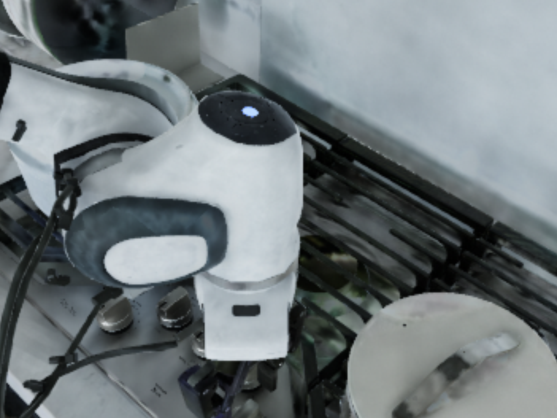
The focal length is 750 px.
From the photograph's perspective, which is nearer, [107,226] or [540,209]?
[107,226]

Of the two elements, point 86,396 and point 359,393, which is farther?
point 86,396

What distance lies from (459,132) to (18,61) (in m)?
0.673

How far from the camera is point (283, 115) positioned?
0.545 m

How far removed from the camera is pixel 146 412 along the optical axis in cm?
83.9

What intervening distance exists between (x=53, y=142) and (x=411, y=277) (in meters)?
0.576

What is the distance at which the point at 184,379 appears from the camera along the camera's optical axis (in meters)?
0.667

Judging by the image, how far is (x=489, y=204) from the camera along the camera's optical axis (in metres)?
1.091

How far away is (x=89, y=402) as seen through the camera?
33.51 inches

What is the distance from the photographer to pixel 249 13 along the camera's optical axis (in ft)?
4.196

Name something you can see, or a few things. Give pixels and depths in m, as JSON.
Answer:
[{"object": "pot lid", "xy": [440, 391], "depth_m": 0.644}, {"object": "hob grate", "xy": [432, 191], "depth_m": 1.068}]

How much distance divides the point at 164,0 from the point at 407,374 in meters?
0.943

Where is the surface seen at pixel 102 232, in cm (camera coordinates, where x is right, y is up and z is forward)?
(-11.7, -1.6, 51.3)

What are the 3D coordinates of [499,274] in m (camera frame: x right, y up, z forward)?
(0.284, -0.084, 0.948)

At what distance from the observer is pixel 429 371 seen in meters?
0.682

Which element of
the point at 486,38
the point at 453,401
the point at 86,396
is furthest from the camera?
the point at 486,38

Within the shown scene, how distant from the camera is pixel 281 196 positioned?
543mm

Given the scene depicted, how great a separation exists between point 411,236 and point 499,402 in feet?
1.473
